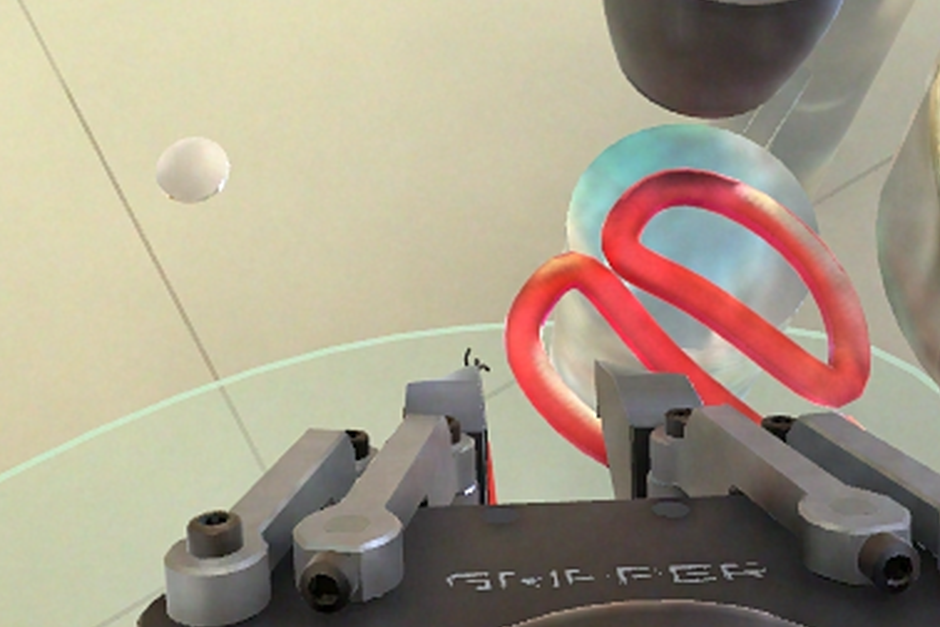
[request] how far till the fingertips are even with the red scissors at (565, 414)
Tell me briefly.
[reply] Still 0.8 in.
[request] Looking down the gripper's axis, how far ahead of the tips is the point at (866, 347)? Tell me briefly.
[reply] 1.1 in along the approach axis.
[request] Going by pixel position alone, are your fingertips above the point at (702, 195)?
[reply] No.
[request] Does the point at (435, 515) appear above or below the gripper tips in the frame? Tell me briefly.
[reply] In the frame, the point at (435, 515) is below the gripper tips.
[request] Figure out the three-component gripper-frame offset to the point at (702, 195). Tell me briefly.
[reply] Estimate: 1.7 in right, 1.1 in up and 2.0 in forward.
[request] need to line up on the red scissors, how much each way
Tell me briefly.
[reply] Go 0.3 in right and 0.6 in down.
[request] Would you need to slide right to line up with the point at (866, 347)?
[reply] Yes
